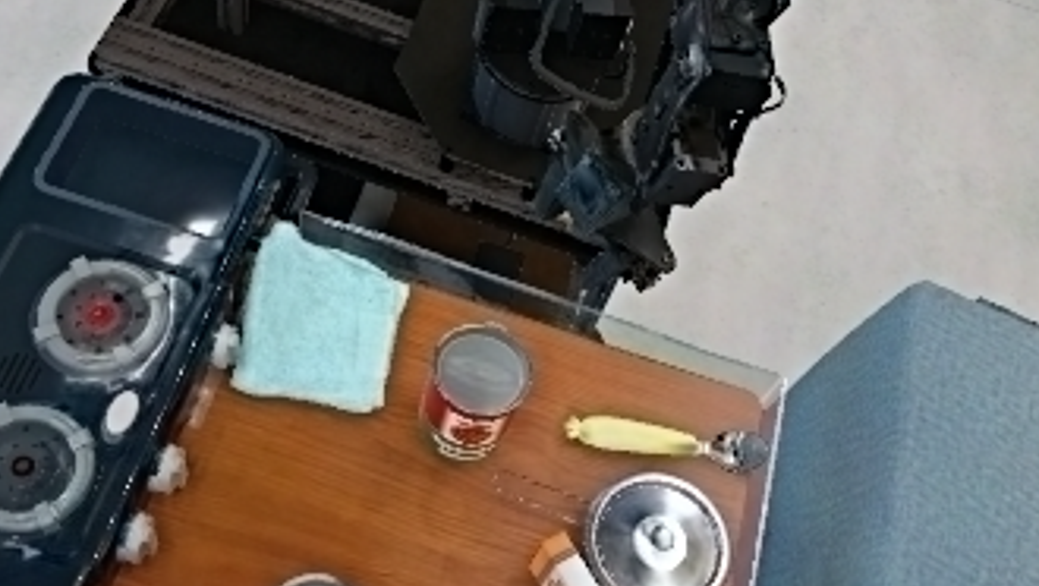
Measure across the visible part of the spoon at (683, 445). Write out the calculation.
Actual span ≈ 14.7 cm
Opposite edges: (566, 433), (767, 454)
Span in the image = √((767 − 566)² + (454 − 433)²) = 202 px
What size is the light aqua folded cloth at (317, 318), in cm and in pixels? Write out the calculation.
Actual span ≈ 10.6 cm
Opposite edges: (245, 302), (393, 335)
Span in the image = √((393 − 245)² + (335 − 302)²) = 152 px
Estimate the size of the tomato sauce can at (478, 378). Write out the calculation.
Actual span ≈ 9.9 cm
Opposite edges: (459, 459), (493, 321)
Span in the image = √((493 − 459)² + (459 − 321)²) = 142 px
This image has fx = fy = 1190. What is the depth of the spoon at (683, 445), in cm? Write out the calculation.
Distance from the camera = focal length × actual span ÷ span in the image = 1190 × 14.7 ÷ 202 = 86.6 cm
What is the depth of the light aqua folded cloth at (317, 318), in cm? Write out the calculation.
Distance from the camera = focal length × actual span ÷ span in the image = 1190 × 10.6 ÷ 152 = 83.0 cm
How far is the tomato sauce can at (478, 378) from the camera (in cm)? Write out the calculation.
Distance from the camera = focal length × actual span ÷ span in the image = 1190 × 9.9 ÷ 142 = 83.0 cm
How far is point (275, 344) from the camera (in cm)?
82.6
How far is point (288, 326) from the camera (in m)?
0.832
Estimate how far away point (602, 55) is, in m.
0.879
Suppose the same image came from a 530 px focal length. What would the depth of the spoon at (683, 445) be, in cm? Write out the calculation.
Distance from the camera = focal length × actual span ÷ span in the image = 530 × 14.7 ÷ 202 = 38.6 cm
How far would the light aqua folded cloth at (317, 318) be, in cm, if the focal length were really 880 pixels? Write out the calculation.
Distance from the camera = focal length × actual span ÷ span in the image = 880 × 10.6 ÷ 152 = 61.4 cm
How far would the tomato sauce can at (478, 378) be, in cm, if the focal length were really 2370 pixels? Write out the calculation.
Distance from the camera = focal length × actual span ÷ span in the image = 2370 × 9.9 ÷ 142 = 165.2 cm
